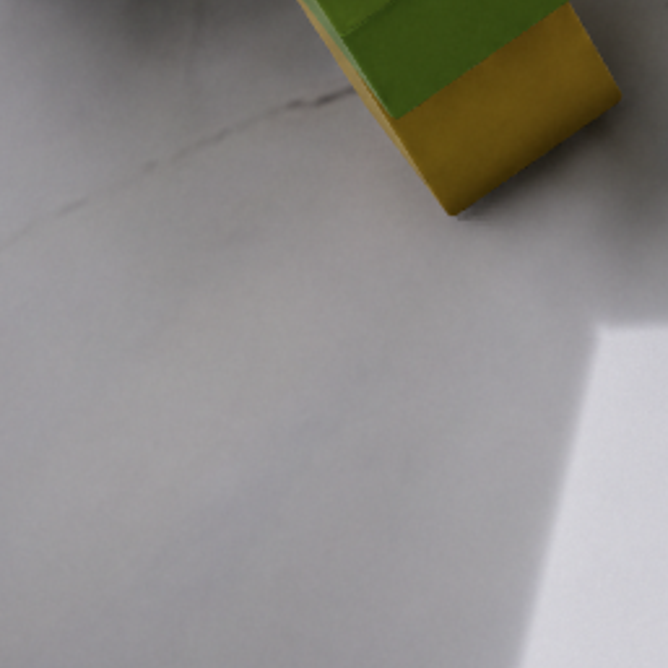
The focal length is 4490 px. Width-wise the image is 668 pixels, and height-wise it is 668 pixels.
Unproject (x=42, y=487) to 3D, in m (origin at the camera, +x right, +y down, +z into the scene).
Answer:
(-0.043, 0.023, 0.670)

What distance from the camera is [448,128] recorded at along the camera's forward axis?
65.6 centimetres

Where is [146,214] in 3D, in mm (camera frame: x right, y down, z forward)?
(-29, -18, 695)

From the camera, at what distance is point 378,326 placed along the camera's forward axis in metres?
0.662

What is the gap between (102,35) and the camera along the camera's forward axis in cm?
72.4

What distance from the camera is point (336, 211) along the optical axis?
679 millimetres

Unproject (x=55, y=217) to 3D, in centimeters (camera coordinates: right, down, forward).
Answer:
(-4.3, -1.8, 70.3)

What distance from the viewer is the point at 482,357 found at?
0.649 meters

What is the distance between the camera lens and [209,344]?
2.210 feet

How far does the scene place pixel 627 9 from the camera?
679mm

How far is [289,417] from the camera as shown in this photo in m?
0.658

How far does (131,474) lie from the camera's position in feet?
2.180

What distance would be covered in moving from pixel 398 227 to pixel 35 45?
8.7 centimetres
